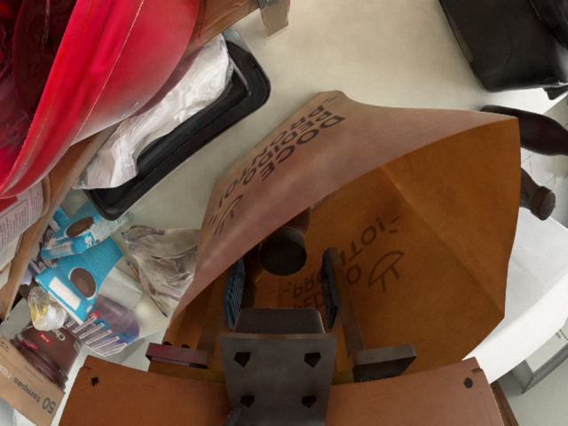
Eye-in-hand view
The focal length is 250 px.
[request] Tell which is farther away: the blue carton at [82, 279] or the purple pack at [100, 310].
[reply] The purple pack lies farther out.
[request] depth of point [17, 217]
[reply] Maybe 15 cm.
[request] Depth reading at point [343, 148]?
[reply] It's about 9 cm away.
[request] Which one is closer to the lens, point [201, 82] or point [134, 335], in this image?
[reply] Pretty sure it's point [201, 82].
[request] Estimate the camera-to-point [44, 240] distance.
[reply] Looks like 32 cm.
